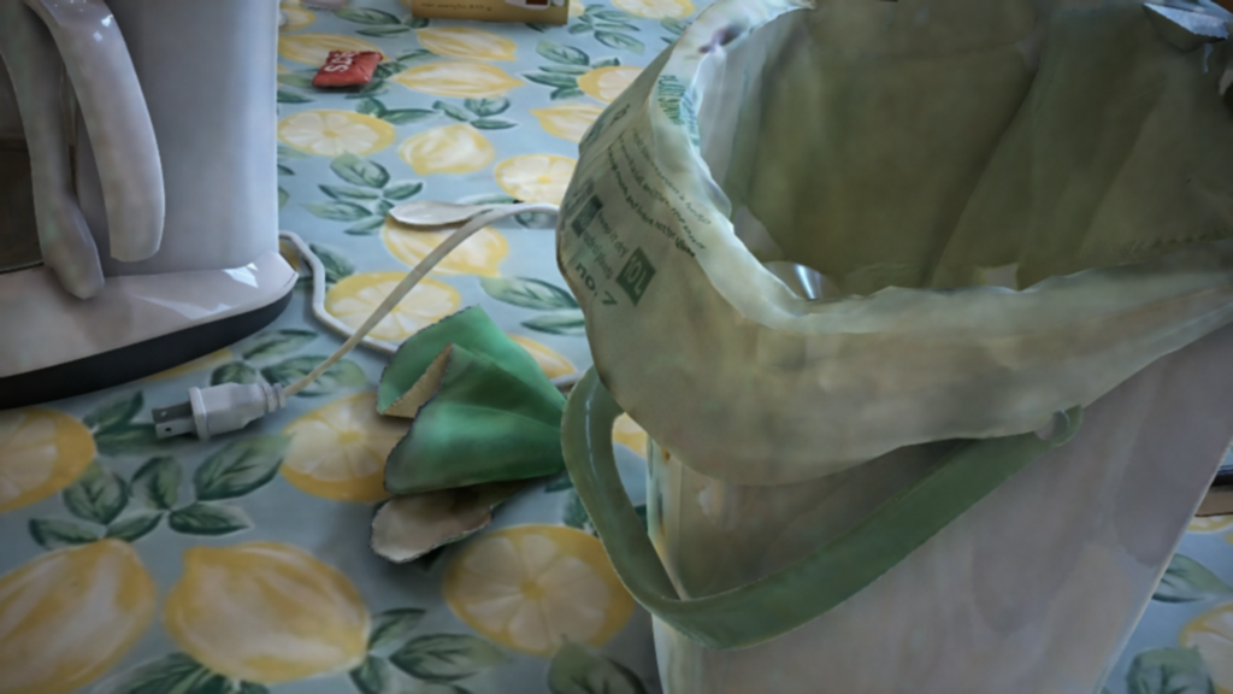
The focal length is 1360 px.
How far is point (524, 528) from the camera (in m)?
0.573
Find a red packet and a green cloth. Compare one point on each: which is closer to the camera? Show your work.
Red packet: pixel (346, 75), depth ≈ 94.8 cm
Green cloth: pixel (476, 403), depth ≈ 60.5 cm
Depths: 60.5 < 94.8
Closer to the camera: green cloth
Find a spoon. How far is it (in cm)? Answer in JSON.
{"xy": [444, 211], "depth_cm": 80.5}
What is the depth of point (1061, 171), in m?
0.483
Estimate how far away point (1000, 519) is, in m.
0.370
